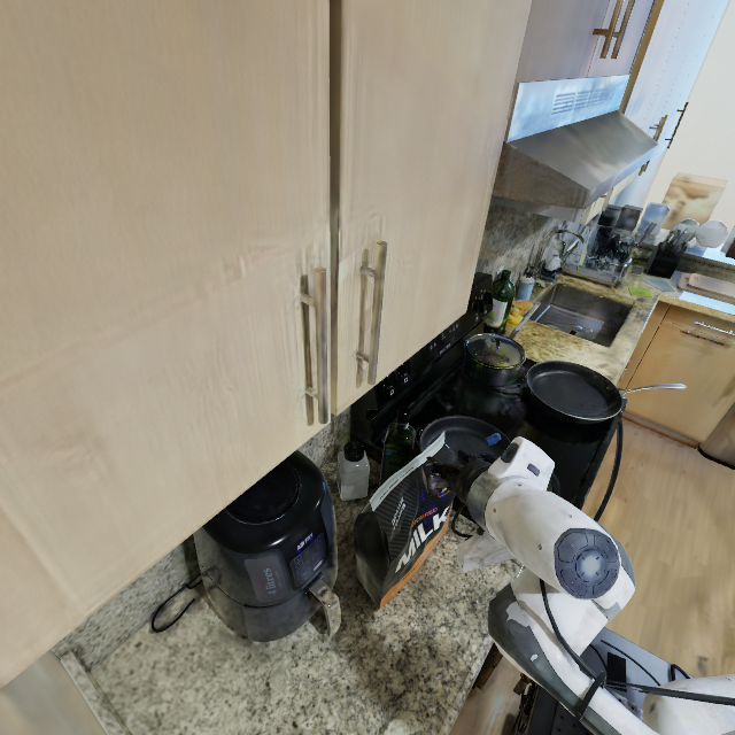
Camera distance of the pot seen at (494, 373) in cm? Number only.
149
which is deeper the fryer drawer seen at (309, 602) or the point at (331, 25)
fryer drawer seen at (309, 602)
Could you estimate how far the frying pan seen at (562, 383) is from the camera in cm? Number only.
157
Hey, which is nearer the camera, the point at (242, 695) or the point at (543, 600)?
point at (543, 600)
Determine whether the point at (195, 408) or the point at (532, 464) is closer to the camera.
point at (195, 408)
